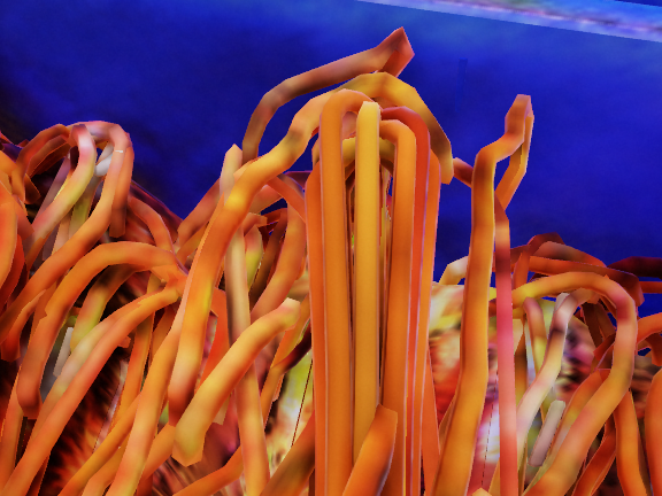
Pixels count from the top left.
The orange strands at pixel (229, 215) has a depth from the camera of 204 mm.
Point (72, 153) has a depth from the camera of 278 mm.
Point (143, 340) has a depth from the camera of 259 mm.
Point (652, 319) has a depth from the camera of 269 mm.
Point (370, 297) has a depth from the camera of 162 mm.
Point (100, 170) has a depth from the camera of 272 mm.
Point (1, 79) is at a depth of 316 mm.
